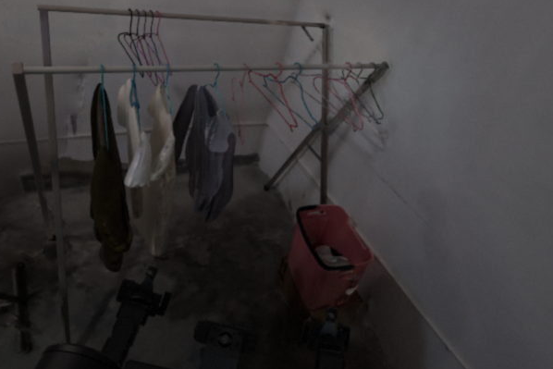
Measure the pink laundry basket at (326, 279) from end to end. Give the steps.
True span ≈ 50.1 cm
Edges: (302, 206), (348, 298)
Apparent span = √((348 − 302)² + (298 − 206)²) = 103 px
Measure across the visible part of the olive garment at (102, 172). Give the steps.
True span ≈ 62.6 cm
Edges: (91, 105), (119, 270)
Apparent span = √((119 − 91)² + (270 − 105)²) = 167 px
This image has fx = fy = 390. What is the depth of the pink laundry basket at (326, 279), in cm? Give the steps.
Distance = focal length × true span / apparent span = 390 × 50.1 / 103 = 189.7 cm
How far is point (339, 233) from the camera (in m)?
2.091
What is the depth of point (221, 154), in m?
1.406
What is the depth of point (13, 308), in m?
1.798
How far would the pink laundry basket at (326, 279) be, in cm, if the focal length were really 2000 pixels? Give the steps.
Distance = focal length × true span / apparent span = 2000 × 50.1 / 103 = 972.8 cm
